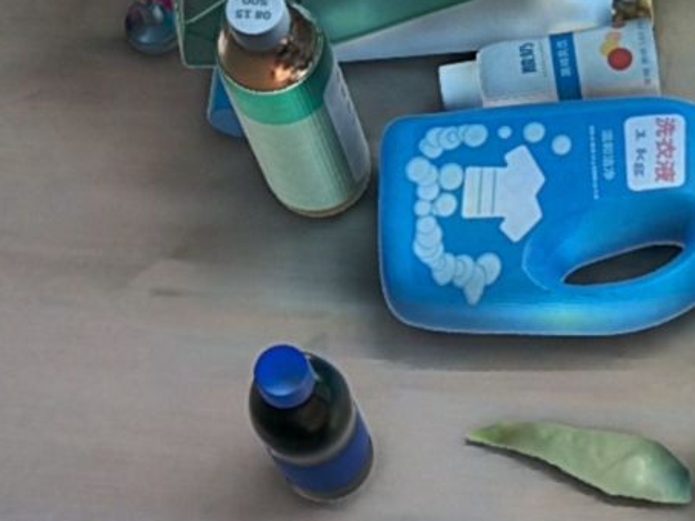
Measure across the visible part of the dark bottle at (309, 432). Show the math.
True size: about 5.4 cm
Edges: (270, 453), (357, 407)
Size in the image = sqrt((357 - 270)^2 + (453 - 407)^2) = 98 px
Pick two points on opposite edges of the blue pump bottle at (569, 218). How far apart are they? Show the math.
True size: about 13.7 cm
Edges: (563, 99), (576, 334)
Size in the image = sqrt((576 - 563)^2 + (334 - 99)^2) = 235 px
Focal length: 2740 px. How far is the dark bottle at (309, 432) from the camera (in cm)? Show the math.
Distance from the camera = focal length * true size / size in the image = 2740 * 5.4 / 98 = 151.0 cm
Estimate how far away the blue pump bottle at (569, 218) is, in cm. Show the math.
Distance from the camera = focal length * true size / size in the image = 2740 * 13.7 / 235 = 159.7 cm
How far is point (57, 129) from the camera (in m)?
1.660
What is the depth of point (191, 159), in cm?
164.5
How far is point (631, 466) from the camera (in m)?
1.544
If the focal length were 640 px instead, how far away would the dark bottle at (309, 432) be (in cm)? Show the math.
Distance from the camera = focal length * true size / size in the image = 640 * 5.4 / 98 = 35.3 cm
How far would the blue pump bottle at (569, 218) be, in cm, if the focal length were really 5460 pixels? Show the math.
Distance from the camera = focal length * true size / size in the image = 5460 * 13.7 / 235 = 318.3 cm
